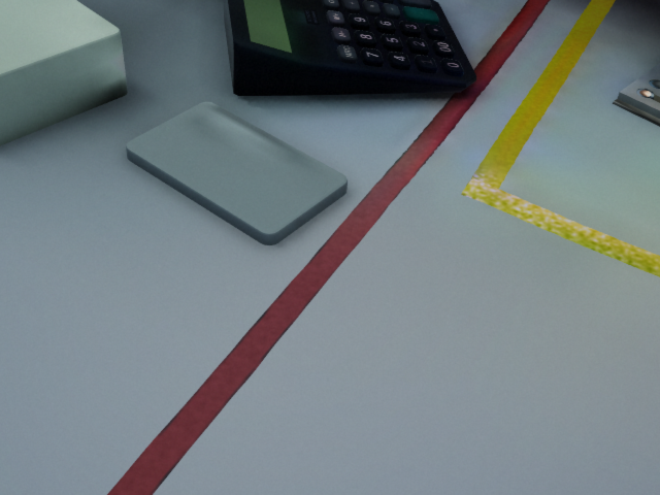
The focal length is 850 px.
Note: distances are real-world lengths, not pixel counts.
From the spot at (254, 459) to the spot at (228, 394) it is 3.2 centimetres.
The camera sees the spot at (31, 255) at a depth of 39.0 centimetres.
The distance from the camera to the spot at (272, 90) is 49.3 centimetres.
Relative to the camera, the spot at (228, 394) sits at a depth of 33.8 centimetres.
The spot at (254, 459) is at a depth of 31.7 centimetres.
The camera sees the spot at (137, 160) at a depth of 44.0 centimetres.
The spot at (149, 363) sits 34.8 centimetres from the camera.
